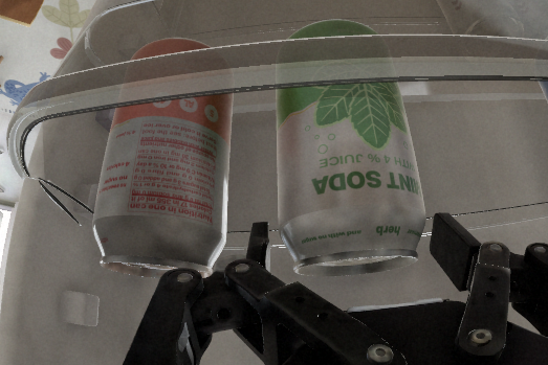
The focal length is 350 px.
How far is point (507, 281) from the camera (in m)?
0.085
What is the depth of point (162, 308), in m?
0.088
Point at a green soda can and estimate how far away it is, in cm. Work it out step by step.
Location: (325, 149)
Endpoints: (277, 184), (418, 175)
Span in pixels = sqrt((418 - 277)^2 + (184 - 175)^2) = 141 px
Physical span: about 6.0 cm
Distance from the camera = focal length * physical span / span in pixels = 350 * 6.0 / 141 = 14.9 cm
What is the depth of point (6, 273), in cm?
12.4
